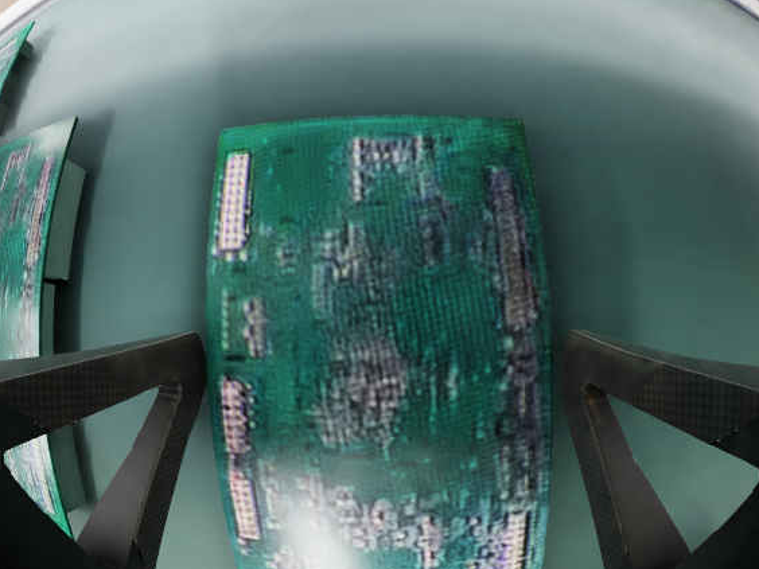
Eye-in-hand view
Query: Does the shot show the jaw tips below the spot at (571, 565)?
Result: No.
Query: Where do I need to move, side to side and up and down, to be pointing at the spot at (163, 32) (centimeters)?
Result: 10.4 cm left and 10.9 cm up.
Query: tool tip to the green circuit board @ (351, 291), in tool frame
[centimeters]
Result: Estimate: 0.6 cm left, 1.5 cm up and 0.6 cm forward.
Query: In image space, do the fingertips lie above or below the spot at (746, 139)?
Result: The fingertips appear below the spot at (746, 139) in the photo.
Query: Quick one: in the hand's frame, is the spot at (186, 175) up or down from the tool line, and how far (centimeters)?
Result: A correction of 4.1 cm up.
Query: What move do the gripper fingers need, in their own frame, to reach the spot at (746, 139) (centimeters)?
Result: 19.9 cm right, 7.2 cm up and 6.9 cm forward.
